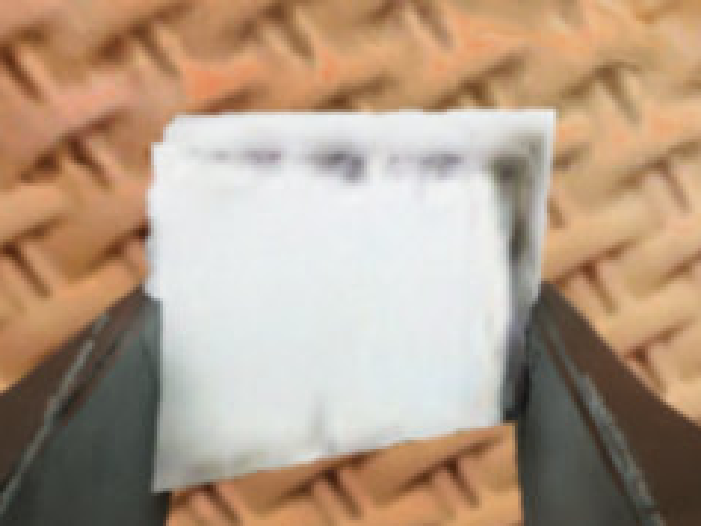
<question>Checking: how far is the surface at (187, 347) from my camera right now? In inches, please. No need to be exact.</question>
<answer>roughly 5 in</answer>
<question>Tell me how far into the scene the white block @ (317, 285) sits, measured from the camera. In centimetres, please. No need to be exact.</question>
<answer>roughly 13 cm</answer>
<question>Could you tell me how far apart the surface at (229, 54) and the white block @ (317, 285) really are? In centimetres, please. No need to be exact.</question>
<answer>roughly 8 cm</answer>
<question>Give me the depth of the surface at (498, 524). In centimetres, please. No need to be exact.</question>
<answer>roughly 24 cm</answer>
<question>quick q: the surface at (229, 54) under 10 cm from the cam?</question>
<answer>no</answer>
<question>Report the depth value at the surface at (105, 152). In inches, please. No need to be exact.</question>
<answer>roughly 8 in</answer>
